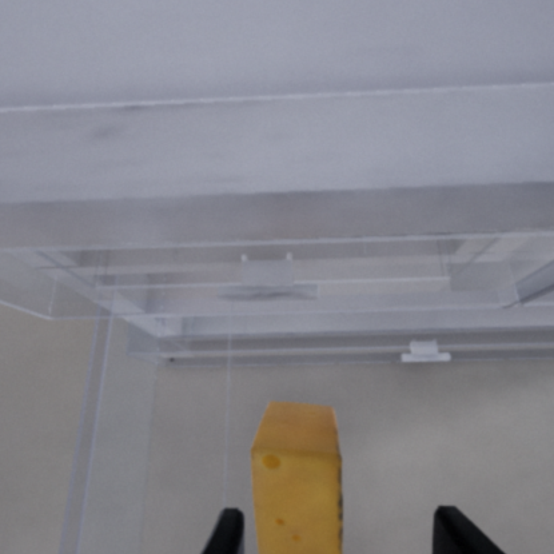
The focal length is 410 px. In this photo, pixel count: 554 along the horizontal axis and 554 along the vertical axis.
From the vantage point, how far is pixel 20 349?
11.83 inches

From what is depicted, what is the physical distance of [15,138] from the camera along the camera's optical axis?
7.2cm

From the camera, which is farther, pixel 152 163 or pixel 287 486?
pixel 287 486

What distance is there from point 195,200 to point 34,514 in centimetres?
29.1

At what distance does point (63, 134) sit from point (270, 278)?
63mm

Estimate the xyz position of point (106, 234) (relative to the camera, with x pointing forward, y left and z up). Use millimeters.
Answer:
(80, 33, 8)

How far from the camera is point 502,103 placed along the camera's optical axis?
70 mm

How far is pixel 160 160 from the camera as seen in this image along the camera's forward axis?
0.070 m

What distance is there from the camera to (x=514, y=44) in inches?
3.09

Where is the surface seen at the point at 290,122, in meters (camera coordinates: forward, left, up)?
(0.071, -0.002, 0.027)

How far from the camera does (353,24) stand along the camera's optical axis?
8.2cm

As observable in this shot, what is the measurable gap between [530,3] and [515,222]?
4.6 centimetres

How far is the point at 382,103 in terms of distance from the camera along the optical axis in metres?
0.071

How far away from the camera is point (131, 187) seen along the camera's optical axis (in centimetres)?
6.8

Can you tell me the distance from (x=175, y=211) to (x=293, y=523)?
13.9cm

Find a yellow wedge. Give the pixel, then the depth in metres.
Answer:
(307,443), 0.154 metres
